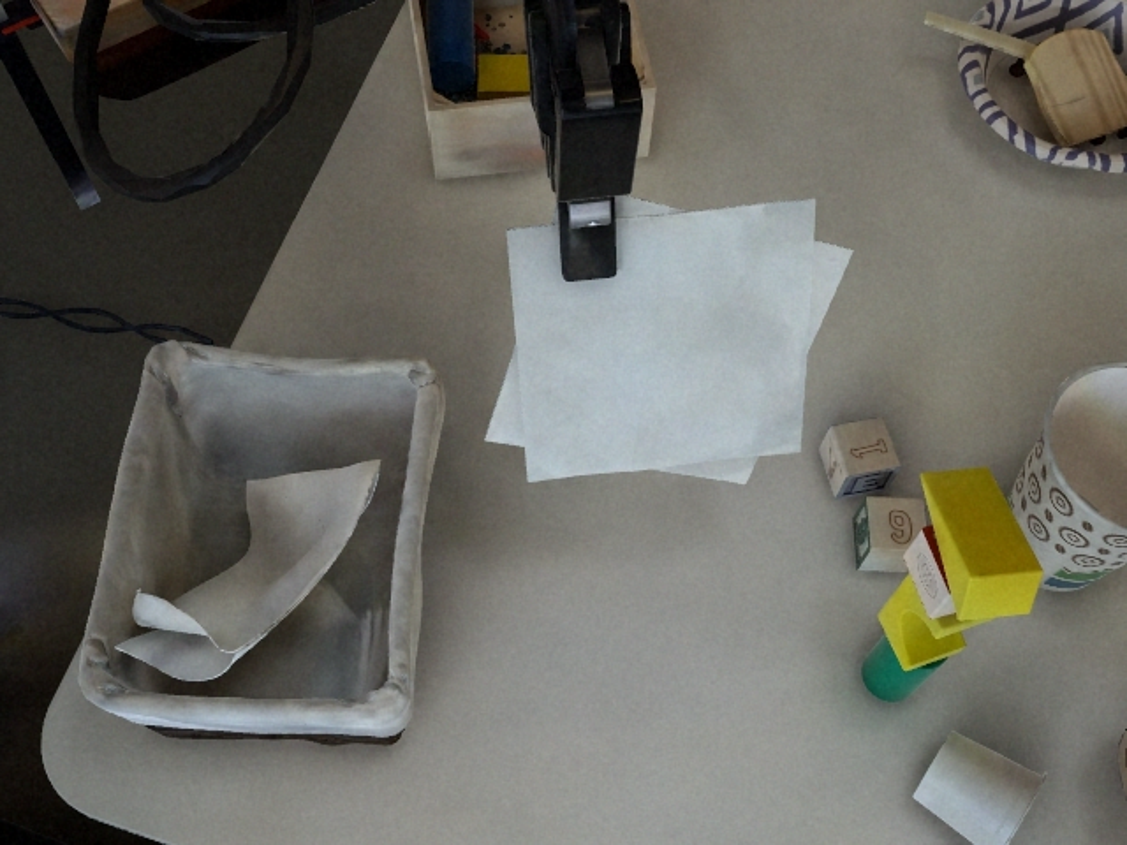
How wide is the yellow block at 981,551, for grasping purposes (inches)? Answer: 1.2 inches.
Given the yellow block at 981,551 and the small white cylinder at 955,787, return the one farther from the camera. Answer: The small white cylinder.
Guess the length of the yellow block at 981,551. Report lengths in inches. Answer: 2.5 inches.
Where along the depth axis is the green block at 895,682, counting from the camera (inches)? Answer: 24.2 inches.
